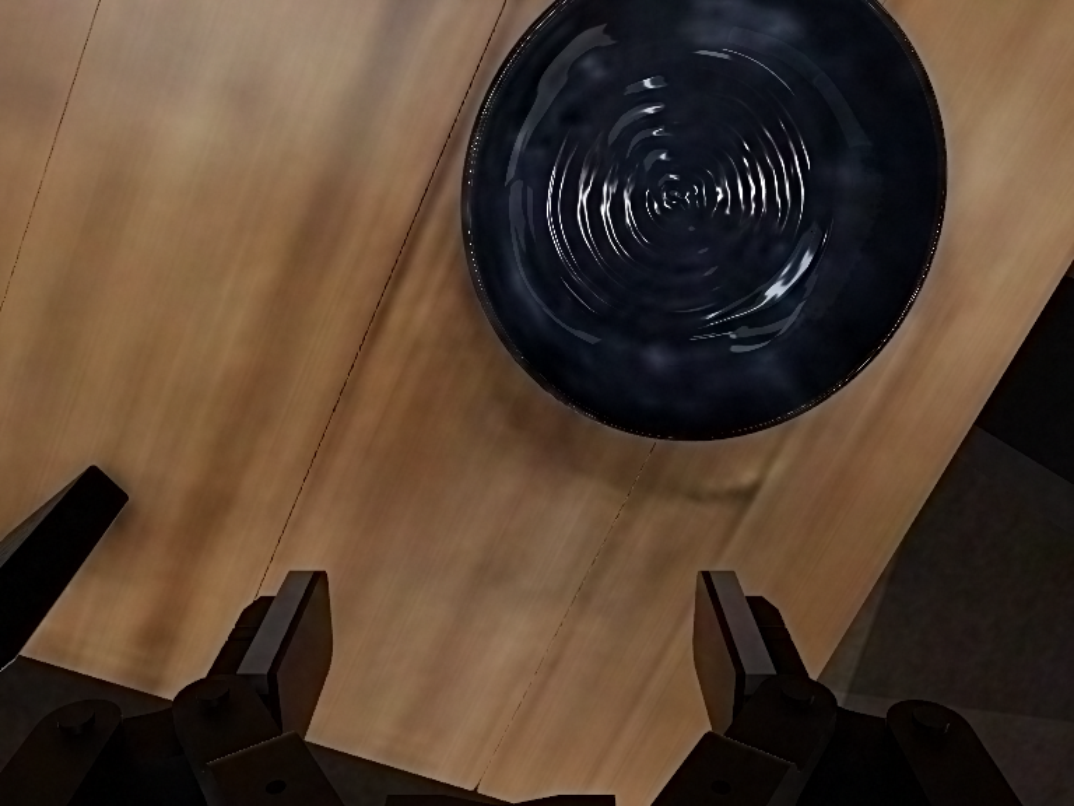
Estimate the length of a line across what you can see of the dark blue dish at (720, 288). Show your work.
Physical size ≈ 20.1 cm
Opposite edges: (461, 221), (942, 221)
Size in pixels = 942 − 461 = 481 px
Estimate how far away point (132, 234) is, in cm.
40.8
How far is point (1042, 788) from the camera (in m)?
1.252
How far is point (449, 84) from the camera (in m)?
0.404
